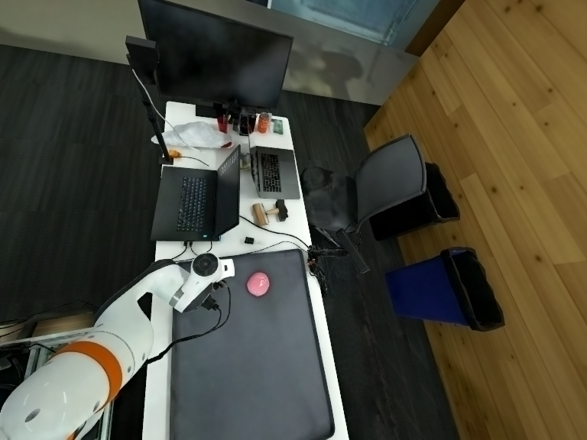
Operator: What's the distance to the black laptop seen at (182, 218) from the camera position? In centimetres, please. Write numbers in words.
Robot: ninety-eight centimetres
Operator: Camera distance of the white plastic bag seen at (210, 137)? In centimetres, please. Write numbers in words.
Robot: one hundred twelve centimetres
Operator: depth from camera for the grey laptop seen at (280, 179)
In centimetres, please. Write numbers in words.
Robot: one hundred twenty-four centimetres
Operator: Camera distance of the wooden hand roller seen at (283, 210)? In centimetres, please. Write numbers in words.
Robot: one hundred fourteen centimetres
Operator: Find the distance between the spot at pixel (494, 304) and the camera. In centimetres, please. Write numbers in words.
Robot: one hundred forty-four centimetres
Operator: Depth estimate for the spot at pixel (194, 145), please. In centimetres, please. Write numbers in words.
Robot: one hundred thirteen centimetres
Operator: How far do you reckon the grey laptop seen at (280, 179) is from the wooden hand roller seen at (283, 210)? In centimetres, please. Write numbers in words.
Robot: twenty-two centimetres
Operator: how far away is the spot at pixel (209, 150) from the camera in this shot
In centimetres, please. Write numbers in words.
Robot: one hundred eighteen centimetres
